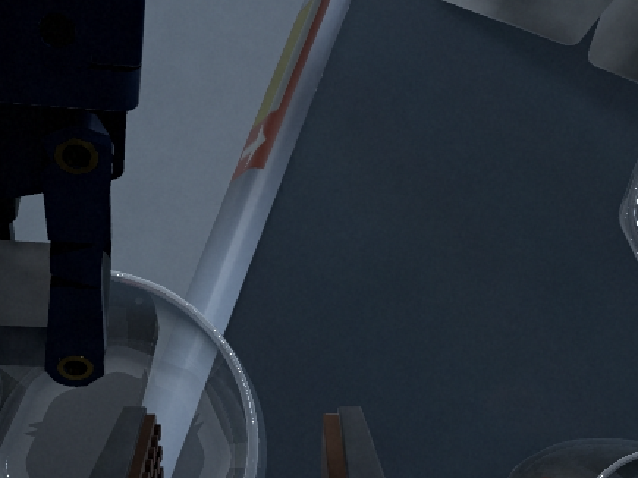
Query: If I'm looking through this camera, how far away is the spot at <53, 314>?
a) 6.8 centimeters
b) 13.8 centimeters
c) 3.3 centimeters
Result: b)
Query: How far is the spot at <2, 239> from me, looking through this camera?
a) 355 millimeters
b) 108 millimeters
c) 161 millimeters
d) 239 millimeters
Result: c)
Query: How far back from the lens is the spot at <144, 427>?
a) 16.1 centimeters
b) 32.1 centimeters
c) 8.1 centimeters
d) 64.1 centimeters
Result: a)
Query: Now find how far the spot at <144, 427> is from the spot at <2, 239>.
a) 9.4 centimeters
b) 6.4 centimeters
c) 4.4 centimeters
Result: c)
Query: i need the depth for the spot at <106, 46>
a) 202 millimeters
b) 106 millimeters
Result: b)
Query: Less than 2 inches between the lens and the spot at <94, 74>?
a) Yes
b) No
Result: b)
